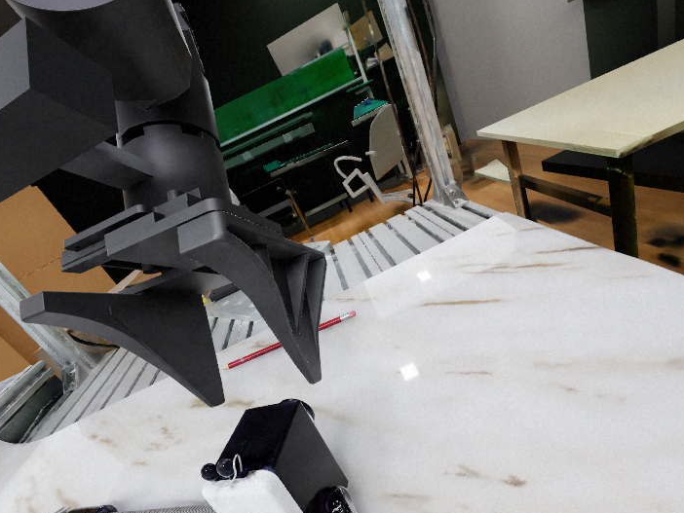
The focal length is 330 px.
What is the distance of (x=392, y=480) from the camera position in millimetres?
224

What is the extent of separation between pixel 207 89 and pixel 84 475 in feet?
1.42

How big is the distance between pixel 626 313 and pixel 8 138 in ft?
1.22

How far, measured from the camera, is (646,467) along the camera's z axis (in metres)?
0.17

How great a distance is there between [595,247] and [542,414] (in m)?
0.21

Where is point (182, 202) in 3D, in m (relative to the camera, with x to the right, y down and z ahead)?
(-0.067, -0.022, 0.140)

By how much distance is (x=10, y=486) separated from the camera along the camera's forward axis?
0.41m

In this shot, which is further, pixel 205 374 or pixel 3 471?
pixel 3 471

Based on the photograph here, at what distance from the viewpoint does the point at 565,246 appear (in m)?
0.36

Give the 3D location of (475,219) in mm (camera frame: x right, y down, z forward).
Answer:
(206, -57, 512)

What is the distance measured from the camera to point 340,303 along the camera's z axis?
1.513 ft

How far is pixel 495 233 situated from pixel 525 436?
0.29 metres

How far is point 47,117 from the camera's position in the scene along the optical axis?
0.339ft

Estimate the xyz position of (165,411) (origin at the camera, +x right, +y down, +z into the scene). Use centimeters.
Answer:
(-21.9, 19.3, 41.1)

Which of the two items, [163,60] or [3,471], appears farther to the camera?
[3,471]

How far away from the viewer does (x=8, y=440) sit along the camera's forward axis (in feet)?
1.63

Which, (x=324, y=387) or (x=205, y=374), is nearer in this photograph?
(x=205, y=374)

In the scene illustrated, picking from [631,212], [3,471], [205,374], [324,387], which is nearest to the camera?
[205,374]

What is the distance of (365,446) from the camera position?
25.4cm

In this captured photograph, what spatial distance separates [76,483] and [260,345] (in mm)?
238

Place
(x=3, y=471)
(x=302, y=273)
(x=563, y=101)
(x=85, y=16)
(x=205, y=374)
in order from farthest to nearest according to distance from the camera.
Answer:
(x=563, y=101), (x=3, y=471), (x=205, y=374), (x=302, y=273), (x=85, y=16)

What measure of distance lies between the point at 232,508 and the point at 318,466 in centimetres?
5.3

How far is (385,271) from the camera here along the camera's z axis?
0.49 metres
